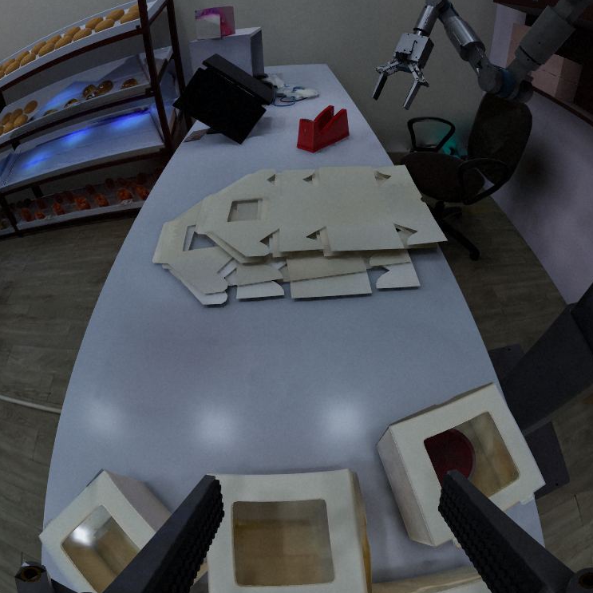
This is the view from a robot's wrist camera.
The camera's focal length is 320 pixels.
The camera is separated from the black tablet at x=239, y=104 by 83 cm.
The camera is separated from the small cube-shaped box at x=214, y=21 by 81 cm.
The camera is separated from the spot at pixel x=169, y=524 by 8 cm.
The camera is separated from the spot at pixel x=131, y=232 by 62 cm.
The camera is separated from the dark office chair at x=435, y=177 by 138 cm.
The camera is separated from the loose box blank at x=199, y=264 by 53 cm.
